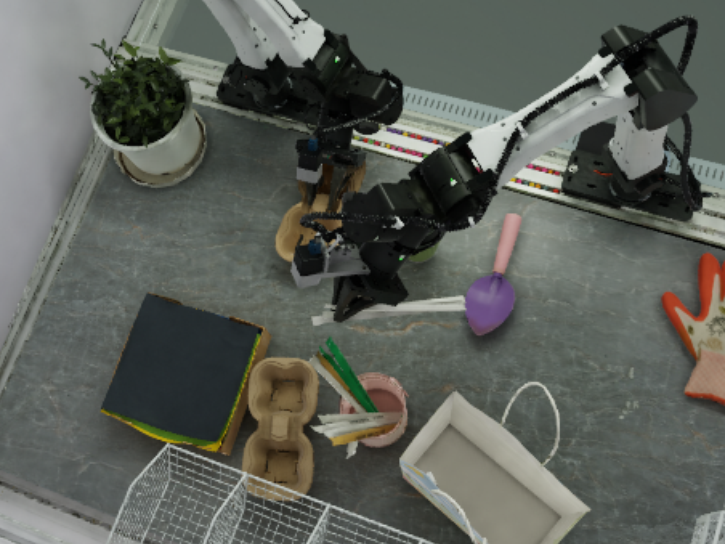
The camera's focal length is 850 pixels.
Q1. The potted plant located at column 153, row 103 is how far from the camera? Answer in feet.
A1. Roughly 4.3 feet from the viewpoint.

Q2. camera to the paper bag located at column 465, row 490 distance pls
Answer in feet.
A2. About 4.2 feet.

Q3. Which of the surface at column 552, row 103 or the surface at column 680, row 323 is the shorter distance from the camera?
A3. That would be the surface at column 552, row 103.

Q4. What's the depth of the surface at column 316, row 193 in this frame? Answer in feet.
A4. Maybe 4.7 feet.

Q5. Along the viewing direction, how far away is the surface at column 424, row 243? Answer in feet.
A5. Around 4.2 feet.

Q6. What is the distance between the paper bag located at column 465, row 490 and the potted plant located at column 153, row 103, measured point to point? Answer in feet.
A6. Approximately 2.5 feet.

Q7. What's the camera's distance to the surface at column 595, row 175? Answer in feet.
A7. Depth: 4.5 feet.

Q8. What's farther from the viewpoint: the surface at column 671, row 469 or the surface at column 119, row 159?
A8. The surface at column 119, row 159 is the more distant one.

